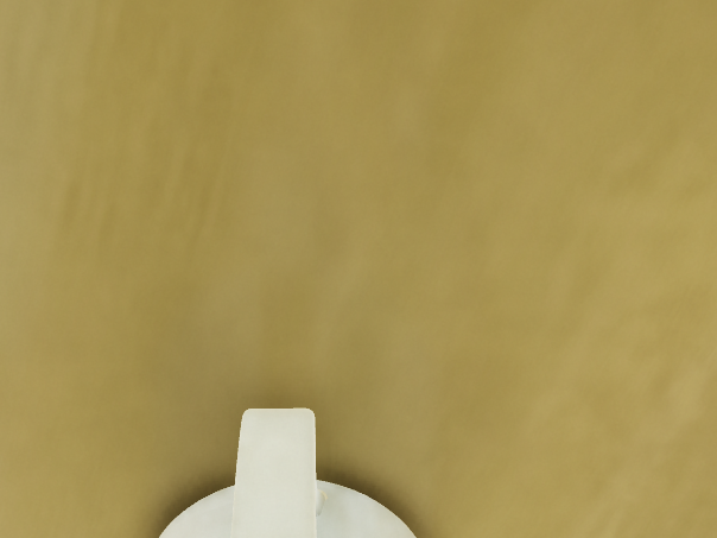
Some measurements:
Relative to the camera, point [264, 272] sits at a depth of 22.9 cm.
The depth gap between point [380, 17] and the farther point [156, 487] is 5.3 cm.
Point [21, 467] sits 25.2 cm from the camera.
Measured in 3D, the distance from point [327, 106] to point [380, 17] is 2.1 cm.
Between point [261, 33] and point [103, 459], the lens is nearest to point [261, 33].
distance from point [156, 487] to point [21, 467] is roughly 3.3 cm
Point [103, 459] and point [261, 33] sit about 11.3 cm from each other.
The depth at point [327, 106] is 21.2 cm.
